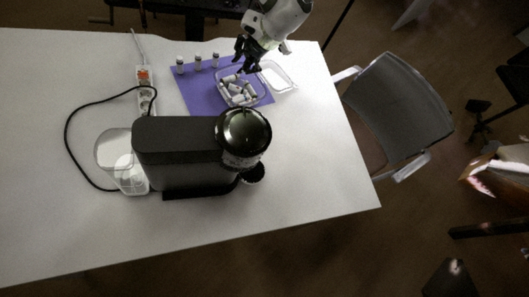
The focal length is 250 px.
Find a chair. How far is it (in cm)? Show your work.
Position in the image: (401, 137)
Edges: (372, 62), (419, 167)
Apparent span = sqrt((419 - 372)**2 + (167 - 62)**2) = 115 px
True span ~ 54.3 cm
Distance from the camera = focal length * true span / apparent span = 250 * 54.3 / 115 = 118.0 cm
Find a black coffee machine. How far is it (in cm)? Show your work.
Position in the image: (176, 160)
Edges: (137, 159), (267, 147)
Apparent span = sqrt((267 - 137)**2 + (159 - 147)**2) = 131 px
True span ~ 26.9 cm
Distance from the camera = focal length * true span / apparent span = 250 * 26.9 / 131 = 51.3 cm
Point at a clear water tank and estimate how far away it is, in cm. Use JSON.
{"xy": [127, 184], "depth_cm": 61.9}
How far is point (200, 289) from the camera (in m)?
1.308
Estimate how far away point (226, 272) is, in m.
1.372
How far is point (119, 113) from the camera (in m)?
0.820
